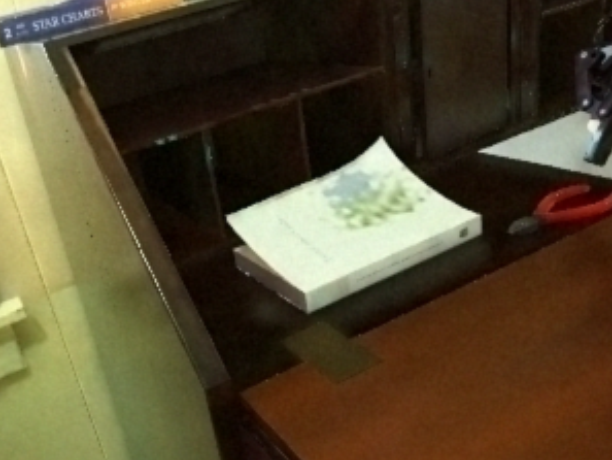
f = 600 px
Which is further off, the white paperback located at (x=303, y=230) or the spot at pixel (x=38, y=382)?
Measured from the camera, the farther of the white paperback located at (x=303, y=230) and the spot at pixel (x=38, y=382) is the spot at pixel (x=38, y=382).
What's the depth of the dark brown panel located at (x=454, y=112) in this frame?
The depth at the dark brown panel located at (x=454, y=112) is 32.0in.
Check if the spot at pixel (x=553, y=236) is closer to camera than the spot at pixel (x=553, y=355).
no
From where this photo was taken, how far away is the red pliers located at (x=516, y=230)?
The red pliers located at (x=516, y=230) are at a depth of 23.9in.
